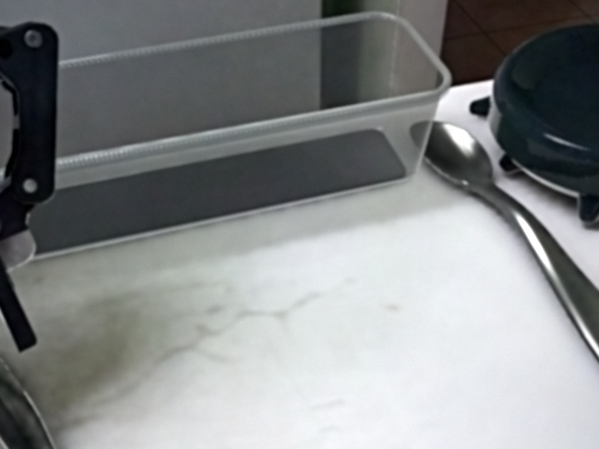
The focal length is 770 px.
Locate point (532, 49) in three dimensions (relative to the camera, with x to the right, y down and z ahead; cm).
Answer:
(12.4, -9.4, 41.1)

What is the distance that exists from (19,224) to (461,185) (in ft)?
0.70

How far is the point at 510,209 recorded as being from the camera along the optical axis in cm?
35.7

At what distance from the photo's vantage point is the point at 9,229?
0.838ft

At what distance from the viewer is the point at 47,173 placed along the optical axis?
25.5 centimetres

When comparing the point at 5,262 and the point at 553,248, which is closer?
the point at 5,262

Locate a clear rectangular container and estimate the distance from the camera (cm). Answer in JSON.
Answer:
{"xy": [337, 112], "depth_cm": 32.6}

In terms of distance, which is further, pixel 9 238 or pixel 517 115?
pixel 517 115

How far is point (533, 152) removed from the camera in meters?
0.36

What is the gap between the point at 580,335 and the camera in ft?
1.03

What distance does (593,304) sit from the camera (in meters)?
0.32

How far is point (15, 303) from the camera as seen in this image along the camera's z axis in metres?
0.26

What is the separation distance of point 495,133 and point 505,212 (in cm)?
5.0

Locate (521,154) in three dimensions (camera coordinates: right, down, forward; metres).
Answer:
(0.107, -0.034, 0.369)

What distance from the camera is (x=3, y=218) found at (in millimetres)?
254

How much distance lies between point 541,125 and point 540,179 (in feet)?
0.09

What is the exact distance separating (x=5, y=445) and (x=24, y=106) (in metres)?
0.12

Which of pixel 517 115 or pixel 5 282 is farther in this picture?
pixel 517 115
